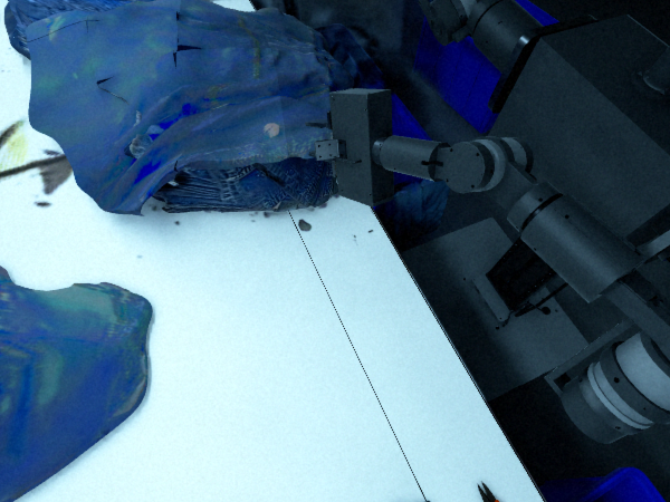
Q1. Please report the distance between the lens and point (x=585, y=356). I need it in mm. Leave out the unit.
A1. 420

Q2. Find the distance between point (x=6, y=35) and the camera. I need it in mm. Leave out the unit.
A2. 1069

Q3. Distance of point (x=166, y=67) from the lens? I need it in mm. Leave out the unit.
A3. 755

Q4. Looking at this photo, what's the depth of point (x=519, y=112)? I need it in mm. Leave out the unit.
A4. 670

Q5. How far apart, point to point, are point (x=336, y=465) and point (x=585, y=356)? I need it in mm. Leave out the unit.
A5. 395

Q6. point (x=336, y=465) further than 1500 millimetres from cam
Yes or no?
A6. no

Q7. How far off is point (x=30, y=475) from whoever took this picture? I need it in mm. Leave out the unit.
A7. 575

Q8. Could you estimate how far point (x=166, y=345) is from the camera? I need it in mm. Leave out the unit.
A8. 700

